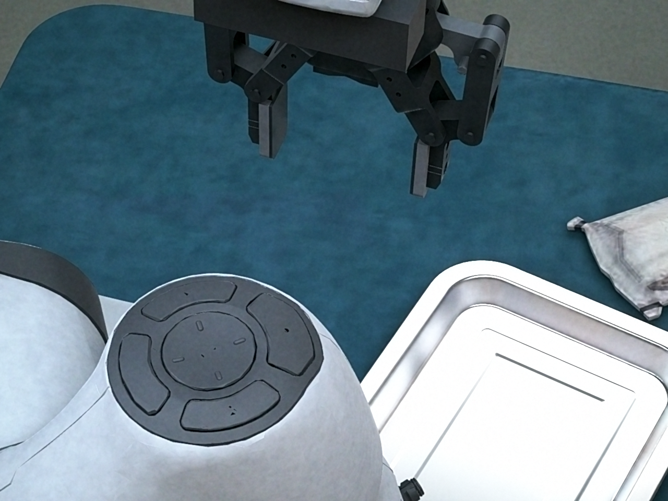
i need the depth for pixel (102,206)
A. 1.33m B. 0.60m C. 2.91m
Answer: A
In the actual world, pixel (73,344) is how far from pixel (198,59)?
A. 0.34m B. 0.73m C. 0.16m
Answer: B
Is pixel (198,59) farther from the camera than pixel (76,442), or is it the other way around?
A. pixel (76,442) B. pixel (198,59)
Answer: B
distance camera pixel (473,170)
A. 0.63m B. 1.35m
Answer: B
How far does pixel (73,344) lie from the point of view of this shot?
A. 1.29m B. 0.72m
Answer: B
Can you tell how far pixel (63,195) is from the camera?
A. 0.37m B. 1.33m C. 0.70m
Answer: B
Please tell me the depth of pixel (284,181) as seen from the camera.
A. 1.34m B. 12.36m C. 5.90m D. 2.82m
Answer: A
